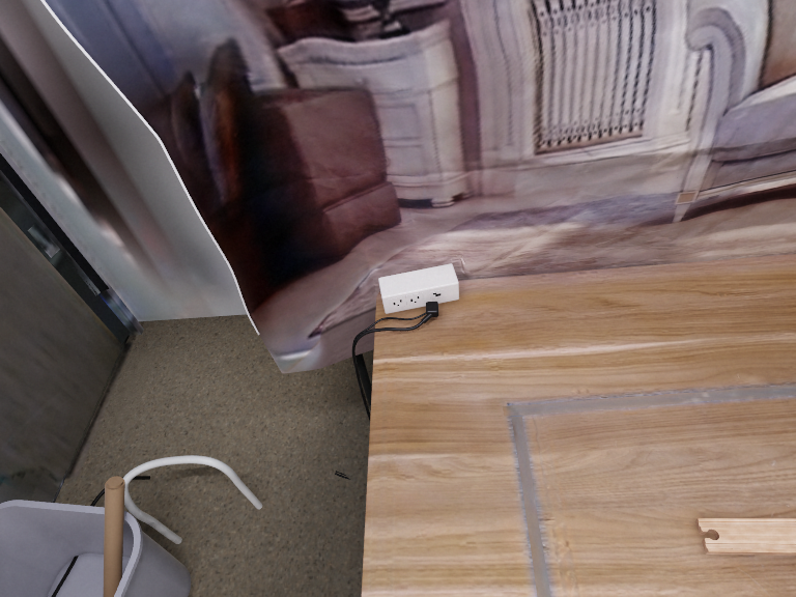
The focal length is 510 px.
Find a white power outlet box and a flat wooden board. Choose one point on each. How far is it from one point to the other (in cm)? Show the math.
White power outlet box: pixel (446, 282), depth ~ 88.9 cm
Flat wooden board: pixel (773, 530), depth ~ 61.1 cm
Gap in the image plane ~ 47.6 cm
Depth gap = 88.9 - 61.1 = 27.8 cm
Total distance = sqrt(gap in the image plane**2 + depth gap**2) = sqrt(47.6**2 + 27.8**2) = 55.1 cm
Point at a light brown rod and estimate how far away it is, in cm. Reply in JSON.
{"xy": [114, 513], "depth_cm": 120.8}
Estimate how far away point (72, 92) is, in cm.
142.4
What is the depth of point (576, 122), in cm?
66.5
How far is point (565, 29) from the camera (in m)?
0.587
